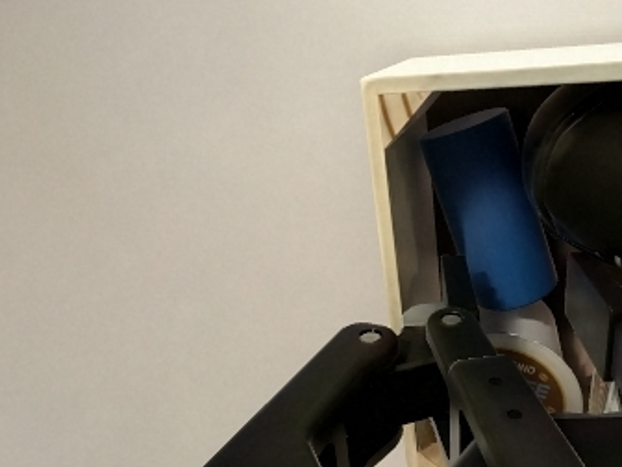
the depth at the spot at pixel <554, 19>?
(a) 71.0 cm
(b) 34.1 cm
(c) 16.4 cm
(c) 16.4 cm
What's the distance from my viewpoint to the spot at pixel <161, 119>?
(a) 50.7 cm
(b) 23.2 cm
(b) 23.2 cm
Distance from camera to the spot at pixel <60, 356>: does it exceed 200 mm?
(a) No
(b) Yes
(b) Yes
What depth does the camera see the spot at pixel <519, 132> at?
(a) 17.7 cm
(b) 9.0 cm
(a) 17.7 cm
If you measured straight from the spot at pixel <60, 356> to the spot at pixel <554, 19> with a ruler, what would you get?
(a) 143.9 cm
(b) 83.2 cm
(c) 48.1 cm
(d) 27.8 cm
(d) 27.8 cm
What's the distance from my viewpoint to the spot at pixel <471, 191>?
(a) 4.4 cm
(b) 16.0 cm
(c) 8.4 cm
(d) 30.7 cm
(b) 16.0 cm
